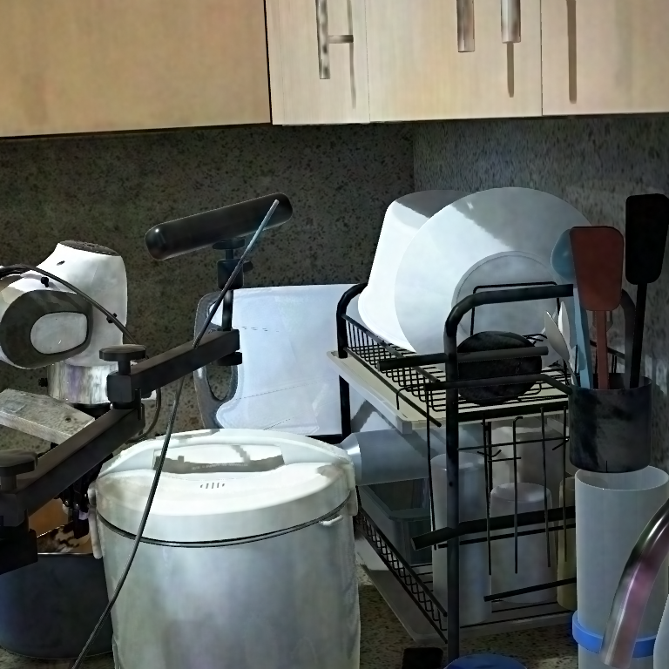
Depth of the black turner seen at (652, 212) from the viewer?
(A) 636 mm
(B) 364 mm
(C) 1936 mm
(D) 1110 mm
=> (D)
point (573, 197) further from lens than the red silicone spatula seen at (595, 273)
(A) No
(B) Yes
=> (B)
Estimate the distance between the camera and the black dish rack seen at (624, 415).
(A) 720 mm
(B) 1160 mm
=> (B)
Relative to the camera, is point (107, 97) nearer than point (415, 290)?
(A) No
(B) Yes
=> (A)
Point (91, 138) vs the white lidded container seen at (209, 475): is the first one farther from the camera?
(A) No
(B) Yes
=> (B)
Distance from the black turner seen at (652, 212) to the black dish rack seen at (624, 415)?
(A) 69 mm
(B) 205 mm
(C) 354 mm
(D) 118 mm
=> (B)
